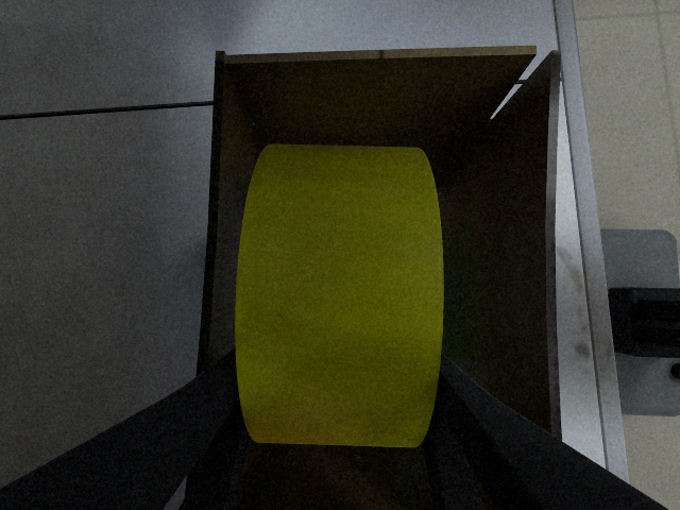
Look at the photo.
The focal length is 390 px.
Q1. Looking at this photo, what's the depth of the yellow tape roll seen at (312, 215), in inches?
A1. The depth is 3.6 inches.

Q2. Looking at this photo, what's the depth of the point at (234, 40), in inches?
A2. The depth is 10.5 inches.

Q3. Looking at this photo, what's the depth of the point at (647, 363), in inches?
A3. The depth is 38.0 inches.

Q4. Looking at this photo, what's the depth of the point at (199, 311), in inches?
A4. The depth is 9.8 inches.

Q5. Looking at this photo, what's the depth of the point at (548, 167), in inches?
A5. The depth is 3.8 inches.

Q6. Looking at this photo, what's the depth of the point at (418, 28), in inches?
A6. The depth is 10.3 inches.

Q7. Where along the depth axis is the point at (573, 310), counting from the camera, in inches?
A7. Roughly 9.4 inches.

